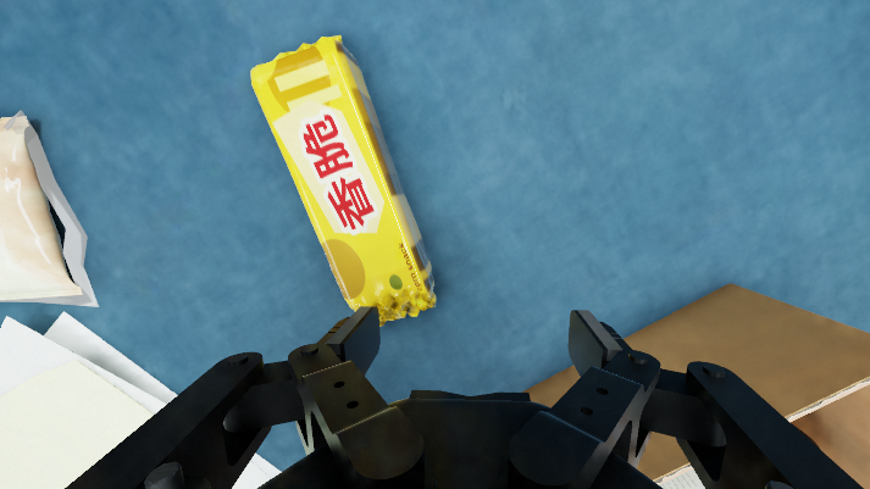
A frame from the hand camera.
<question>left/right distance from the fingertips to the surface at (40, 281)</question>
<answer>left by 31.7 centimetres</answer>
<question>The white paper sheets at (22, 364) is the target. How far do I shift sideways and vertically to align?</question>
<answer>left by 36.3 centimetres and down by 7.9 centimetres</answer>
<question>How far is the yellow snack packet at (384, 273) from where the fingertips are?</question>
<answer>8.9 centimetres</answer>
